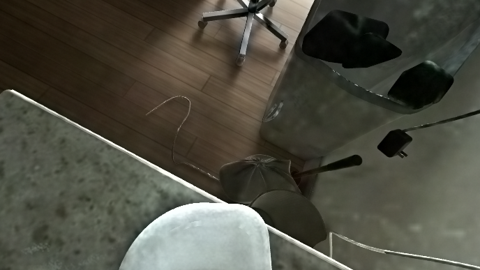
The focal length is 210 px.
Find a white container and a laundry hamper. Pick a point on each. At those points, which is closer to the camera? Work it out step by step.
White container: at (201, 254), depth ≈ 9.0 cm
Laundry hamper: at (377, 10), depth ≈ 68.8 cm
Compare the depths: 9.0 < 68.8
Closer to the camera: white container
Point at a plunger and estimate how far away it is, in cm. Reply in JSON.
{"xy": [355, 161], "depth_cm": 63.5}
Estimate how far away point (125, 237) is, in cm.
11.3
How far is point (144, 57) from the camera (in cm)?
120.5
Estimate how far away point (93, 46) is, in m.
1.184
